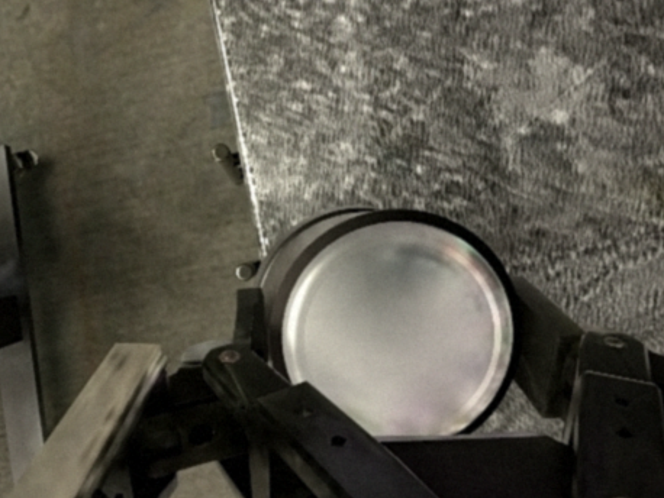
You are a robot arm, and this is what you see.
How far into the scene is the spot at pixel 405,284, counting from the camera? The spot at pixel 405,284 sits about 14.4 cm away.
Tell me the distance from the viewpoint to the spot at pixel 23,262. Maybe 99.7 cm.
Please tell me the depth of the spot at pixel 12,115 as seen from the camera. The camera is 106.5 cm from the spot at pixel 12,115.
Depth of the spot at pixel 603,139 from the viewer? Around 26.4 cm.
